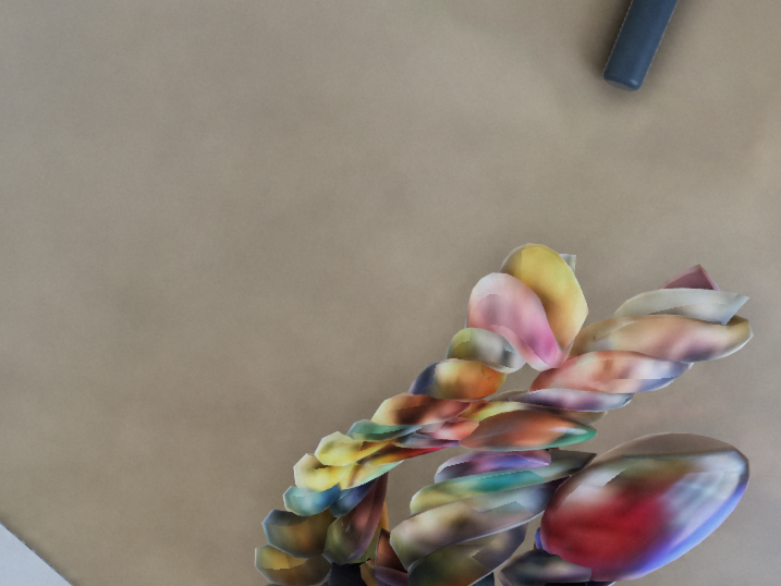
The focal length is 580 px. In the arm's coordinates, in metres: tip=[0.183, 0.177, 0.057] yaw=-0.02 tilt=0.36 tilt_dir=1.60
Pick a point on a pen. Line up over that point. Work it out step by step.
Pen: at (649, 33)
Where the gripper would land: (456, 438)
Error right in the picture ≈ 0.040 m
Error up in the picture ≈ 0.102 m
Picture right, in the arm's axes = (cos(yaw), sin(yaw)) = (cos(-0.02), sin(-0.02)) = (1.000, -0.020)
Picture up, in the arm's axes = (-sin(yaw), cos(yaw)) = (0.020, 1.000)
Move = error right * picture right + error up * picture up = 0.040 * (1.000, -0.020) + 0.102 * (0.020, 1.000) = (0.042, 0.101) m
Goal = tip + move = (0.183, 0.177) + (0.042, 0.101) = (0.225, 0.278) m
Distance to move = sqrt(0.042^2 + 0.101^2) = 0.109 m
Already lined up (within 0.02 m)? 0.109 >= 0.02, so no
